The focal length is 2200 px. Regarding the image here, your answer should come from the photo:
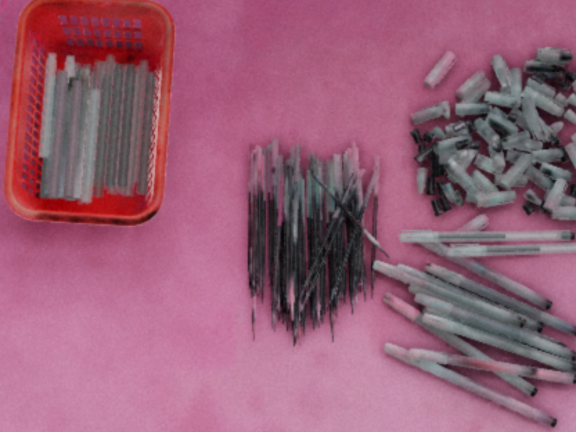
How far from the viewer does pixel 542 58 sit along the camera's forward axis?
205.9cm

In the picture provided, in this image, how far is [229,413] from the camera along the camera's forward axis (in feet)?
6.61

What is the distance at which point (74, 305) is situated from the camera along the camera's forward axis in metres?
2.04

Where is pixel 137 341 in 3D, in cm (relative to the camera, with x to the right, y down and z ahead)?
(-13.9, 11.6, 202.9)

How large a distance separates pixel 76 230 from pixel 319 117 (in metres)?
0.25

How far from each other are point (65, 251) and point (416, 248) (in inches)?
12.81

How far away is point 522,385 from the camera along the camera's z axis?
2007 millimetres

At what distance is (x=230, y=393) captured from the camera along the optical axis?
2.02 m

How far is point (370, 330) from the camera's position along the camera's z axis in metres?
2.03

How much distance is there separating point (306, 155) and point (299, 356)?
0.19 metres

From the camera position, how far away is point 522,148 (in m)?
2.06

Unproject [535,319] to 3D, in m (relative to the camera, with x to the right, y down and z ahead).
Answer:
(0.226, 0.094, 2.023)

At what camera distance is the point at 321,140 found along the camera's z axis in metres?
2.06

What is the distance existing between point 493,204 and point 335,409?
238mm
